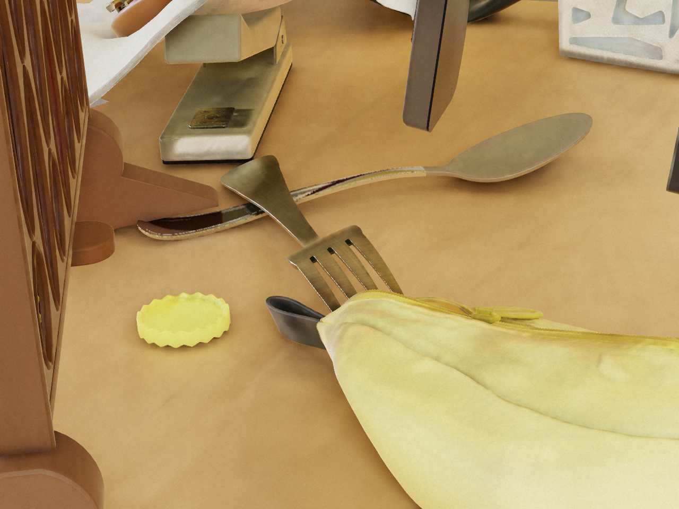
| the spoon at (505, 165) depth estimate | 28.3 in |
| the stapler at (236, 74) range from camera | 32.5 in |
| the surface at (436, 413)-the fork at (271, 198) closer to camera | the surface at (436, 413) |
| the spoon at (505, 165) to the surface at (280, 353) straight line | 7.0 in |
| depth at the yellow disc at (184, 319) | 23.6 in |
| the surface at (491, 200) z distance from camera | 27.3 in |
| depth at the surface at (596, 112) | 30.8 in |
| the surface at (672, 298) camera range | 23.6 in |
